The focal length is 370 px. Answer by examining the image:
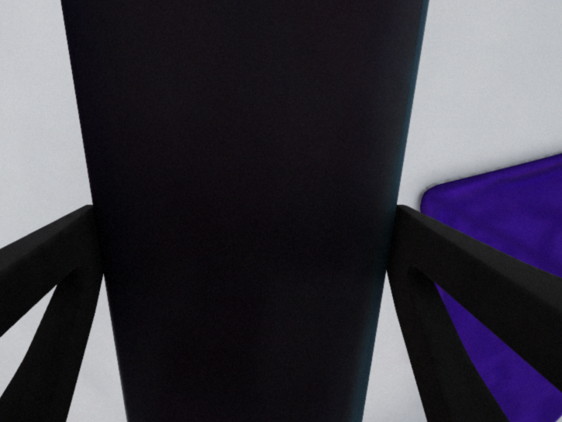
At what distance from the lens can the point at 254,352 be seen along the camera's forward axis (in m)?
0.103

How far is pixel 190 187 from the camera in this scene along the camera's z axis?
0.266ft

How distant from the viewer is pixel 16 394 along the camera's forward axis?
0.219 ft

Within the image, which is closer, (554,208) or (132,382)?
(132,382)

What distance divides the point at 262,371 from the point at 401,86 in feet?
0.268

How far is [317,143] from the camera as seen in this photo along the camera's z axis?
0.264 ft

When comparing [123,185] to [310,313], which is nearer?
[123,185]

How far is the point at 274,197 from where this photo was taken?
8.5 centimetres

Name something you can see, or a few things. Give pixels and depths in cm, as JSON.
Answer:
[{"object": "black phone", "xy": [271, 22], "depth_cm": 6.9}]

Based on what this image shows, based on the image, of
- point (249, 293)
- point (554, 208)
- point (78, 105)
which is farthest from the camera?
point (554, 208)

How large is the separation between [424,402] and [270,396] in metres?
0.045

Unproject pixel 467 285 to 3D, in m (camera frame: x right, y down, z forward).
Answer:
(0.031, 0.012, 0.067)

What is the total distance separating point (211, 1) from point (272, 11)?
0.039ft

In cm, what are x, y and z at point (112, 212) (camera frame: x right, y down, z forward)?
(-3.9, 0.0, 8.1)

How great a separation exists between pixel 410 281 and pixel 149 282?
0.061 m

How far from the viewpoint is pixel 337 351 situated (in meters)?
0.106

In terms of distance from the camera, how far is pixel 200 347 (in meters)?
0.100

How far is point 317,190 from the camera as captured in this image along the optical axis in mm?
85
